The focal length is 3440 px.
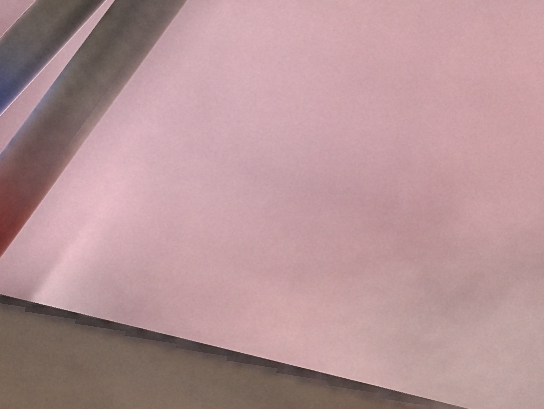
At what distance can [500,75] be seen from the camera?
689 mm

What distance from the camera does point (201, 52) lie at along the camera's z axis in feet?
2.249

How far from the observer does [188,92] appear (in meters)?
0.679

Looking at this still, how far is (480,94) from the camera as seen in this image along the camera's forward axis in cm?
68.5

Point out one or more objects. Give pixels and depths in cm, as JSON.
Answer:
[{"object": "grey marker pen", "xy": [121, 41], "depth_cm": 67.0}]

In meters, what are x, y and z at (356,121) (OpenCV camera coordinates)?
(0.017, -0.016, 0.679)

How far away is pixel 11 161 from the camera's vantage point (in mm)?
649

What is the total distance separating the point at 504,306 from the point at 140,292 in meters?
0.069

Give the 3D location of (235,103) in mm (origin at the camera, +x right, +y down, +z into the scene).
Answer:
(-7, -20, 679)

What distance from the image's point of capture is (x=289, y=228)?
26.08 inches

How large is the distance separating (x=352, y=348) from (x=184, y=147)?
55 millimetres

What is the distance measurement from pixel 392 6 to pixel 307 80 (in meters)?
0.026

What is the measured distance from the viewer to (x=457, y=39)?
69.3 centimetres

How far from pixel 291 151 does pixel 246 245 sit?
0.97 inches

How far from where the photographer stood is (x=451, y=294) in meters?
0.657
